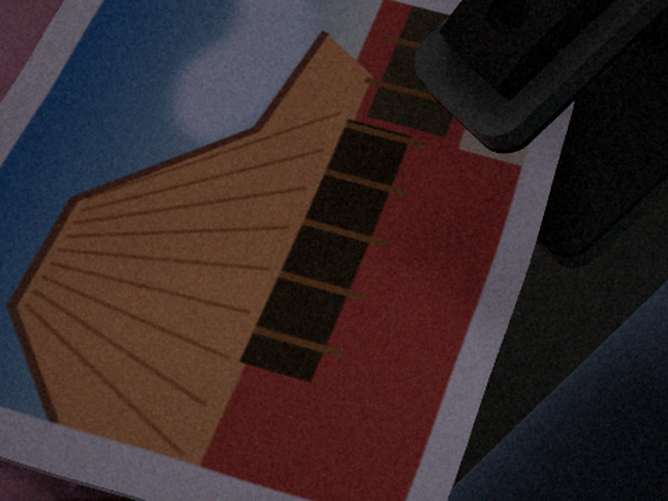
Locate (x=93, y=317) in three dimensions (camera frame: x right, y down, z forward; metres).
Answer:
(-0.037, 0.010, 0.282)

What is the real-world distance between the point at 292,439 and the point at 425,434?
0.020 metres

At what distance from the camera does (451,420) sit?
273 millimetres

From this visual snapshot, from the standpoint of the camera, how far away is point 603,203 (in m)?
0.312

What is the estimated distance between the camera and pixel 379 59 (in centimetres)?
32.1

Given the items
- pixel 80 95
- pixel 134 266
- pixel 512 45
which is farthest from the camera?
pixel 80 95

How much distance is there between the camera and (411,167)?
1.000ft

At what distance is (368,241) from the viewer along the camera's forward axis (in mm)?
294

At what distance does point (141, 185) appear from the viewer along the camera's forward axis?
0.299m

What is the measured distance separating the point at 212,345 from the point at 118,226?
2.8 centimetres

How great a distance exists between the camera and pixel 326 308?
0.285m

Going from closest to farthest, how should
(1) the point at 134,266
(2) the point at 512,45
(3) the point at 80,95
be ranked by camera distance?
1. (2) the point at 512,45
2. (1) the point at 134,266
3. (3) the point at 80,95

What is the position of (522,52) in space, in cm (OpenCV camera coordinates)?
(2.7, -2.9, 26.4)

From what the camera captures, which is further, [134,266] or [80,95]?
[80,95]

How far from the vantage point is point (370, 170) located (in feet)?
0.997

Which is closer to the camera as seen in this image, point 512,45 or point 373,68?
point 512,45

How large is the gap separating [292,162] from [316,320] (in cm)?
3.3

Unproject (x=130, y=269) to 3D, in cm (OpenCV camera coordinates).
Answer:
(-3.2, 0.3, 28.8)

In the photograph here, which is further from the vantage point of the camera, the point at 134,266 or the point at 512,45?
the point at 134,266

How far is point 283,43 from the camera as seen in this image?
32.2cm

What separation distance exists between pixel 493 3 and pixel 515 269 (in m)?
0.046

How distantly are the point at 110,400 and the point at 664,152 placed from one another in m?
0.105
